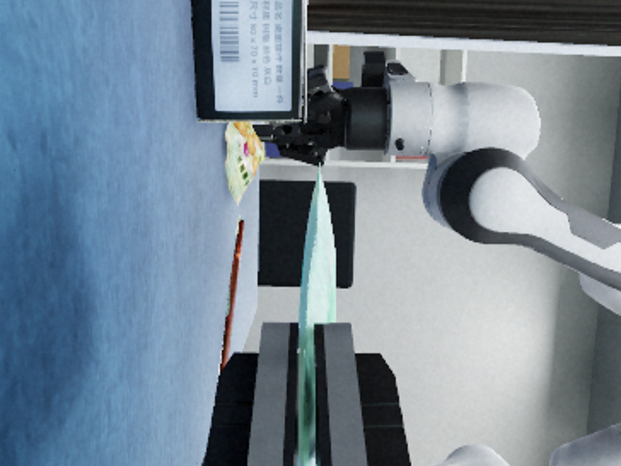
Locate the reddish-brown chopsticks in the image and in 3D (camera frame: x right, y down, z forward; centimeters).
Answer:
[231, 289], at (-9.2, 6.5, 65.5)

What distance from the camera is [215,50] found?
417mm

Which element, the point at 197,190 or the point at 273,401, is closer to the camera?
the point at 273,401

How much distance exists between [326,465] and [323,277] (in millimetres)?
51

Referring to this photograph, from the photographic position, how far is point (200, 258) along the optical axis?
475 mm

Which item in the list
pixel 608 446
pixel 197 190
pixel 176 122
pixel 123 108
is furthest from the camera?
pixel 608 446

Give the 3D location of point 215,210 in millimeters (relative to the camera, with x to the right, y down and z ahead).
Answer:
(-92, -22, 549)

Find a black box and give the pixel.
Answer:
[244,79]

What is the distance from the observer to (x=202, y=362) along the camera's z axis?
496 mm

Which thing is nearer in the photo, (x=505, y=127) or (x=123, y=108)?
(x=123, y=108)

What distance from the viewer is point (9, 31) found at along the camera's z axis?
0.538 feet

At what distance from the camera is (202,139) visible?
1.537 feet

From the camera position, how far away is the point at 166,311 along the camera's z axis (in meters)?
0.361

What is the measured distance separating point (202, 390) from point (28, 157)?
0.361 metres

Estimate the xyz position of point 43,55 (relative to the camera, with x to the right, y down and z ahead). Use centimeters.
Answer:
(-8.8, -5.8, 18.5)

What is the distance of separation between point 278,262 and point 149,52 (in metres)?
1.801

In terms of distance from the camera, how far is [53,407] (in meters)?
0.200

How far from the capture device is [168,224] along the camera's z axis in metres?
0.360

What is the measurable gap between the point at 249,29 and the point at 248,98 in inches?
1.94
